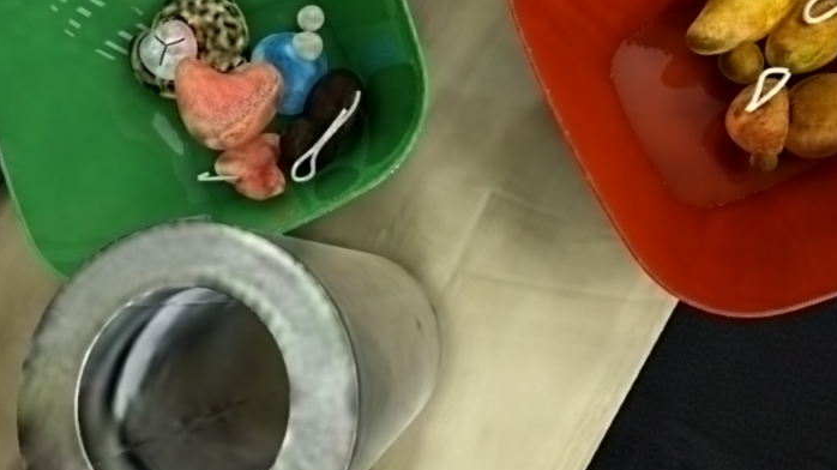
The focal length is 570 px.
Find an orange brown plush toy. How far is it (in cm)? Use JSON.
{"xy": [834, 102], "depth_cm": 25.9}
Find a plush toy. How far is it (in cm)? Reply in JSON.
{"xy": [805, 23], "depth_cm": 26.1}
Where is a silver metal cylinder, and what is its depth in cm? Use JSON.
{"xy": [210, 347], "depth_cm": 23.4}
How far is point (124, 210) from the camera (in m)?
0.296
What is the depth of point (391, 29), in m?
0.275
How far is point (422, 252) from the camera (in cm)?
31.5
